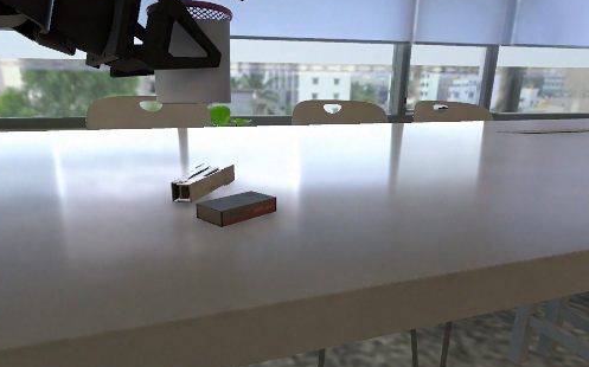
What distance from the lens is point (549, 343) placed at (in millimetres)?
1659

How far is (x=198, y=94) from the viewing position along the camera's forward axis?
36.2cm

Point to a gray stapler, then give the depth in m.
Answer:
(185, 186), 0.283 m

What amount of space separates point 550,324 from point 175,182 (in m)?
1.74

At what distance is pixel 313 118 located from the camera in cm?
153.9

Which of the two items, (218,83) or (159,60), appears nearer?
(159,60)

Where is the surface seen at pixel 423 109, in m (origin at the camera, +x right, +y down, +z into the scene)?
(0.598, -0.346, 1.755)

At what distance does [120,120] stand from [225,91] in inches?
40.89

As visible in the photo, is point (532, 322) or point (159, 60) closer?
point (159, 60)

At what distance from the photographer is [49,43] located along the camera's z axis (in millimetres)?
292

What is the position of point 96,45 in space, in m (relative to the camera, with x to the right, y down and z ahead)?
(-0.177, -0.123, 0.313)

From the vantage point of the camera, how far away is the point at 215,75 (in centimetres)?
37.0

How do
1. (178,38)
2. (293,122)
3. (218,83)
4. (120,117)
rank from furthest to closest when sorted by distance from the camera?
1. (293,122)
2. (120,117)
3. (218,83)
4. (178,38)

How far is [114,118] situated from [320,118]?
0.82 meters

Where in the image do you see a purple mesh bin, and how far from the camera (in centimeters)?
(171, 90), 36.1 centimeters

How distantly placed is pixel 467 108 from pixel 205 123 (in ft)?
4.19

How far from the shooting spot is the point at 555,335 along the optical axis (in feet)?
4.79

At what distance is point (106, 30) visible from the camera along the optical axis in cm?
30.7

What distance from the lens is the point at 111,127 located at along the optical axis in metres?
1.23
